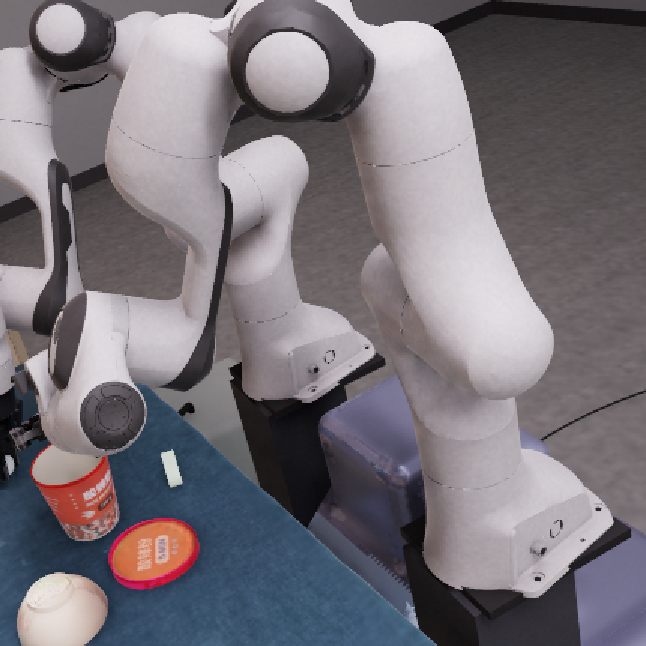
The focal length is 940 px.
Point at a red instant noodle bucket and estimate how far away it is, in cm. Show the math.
Pixel: (78, 481)
Opposite edges: (49, 506), (109, 470)
Apparent span = √((109 − 49)² + (506 − 470)²) = 70 px
Real span ≈ 9.7 cm
Depth = focal length × real span ÷ apparent span = 940 × 9.7 ÷ 70 = 130.3 cm
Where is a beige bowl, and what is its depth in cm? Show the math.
Pixel: (60, 624)
Opposite edges: (31, 587), (87, 642)
Apparent span = √((87 − 31)² + (642 − 587)²) = 78 px
Real span ≈ 9.9 cm
Depth = focal length × real span ÷ apparent span = 940 × 9.9 ÷ 78 = 119.3 cm
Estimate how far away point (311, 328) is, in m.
1.472
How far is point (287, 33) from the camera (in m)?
0.742
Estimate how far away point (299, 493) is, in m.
1.558
